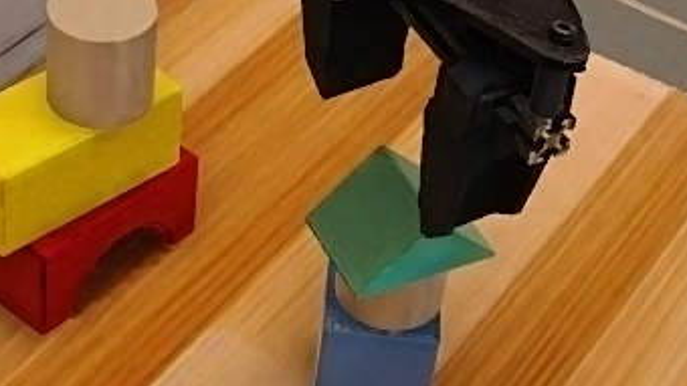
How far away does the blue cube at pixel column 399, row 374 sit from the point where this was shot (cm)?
It's roughly 48.3 cm from the lens.

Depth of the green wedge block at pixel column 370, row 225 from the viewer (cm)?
The green wedge block at pixel column 370, row 225 sits about 44.4 cm away.

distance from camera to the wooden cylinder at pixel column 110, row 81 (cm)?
About 46.6 cm.

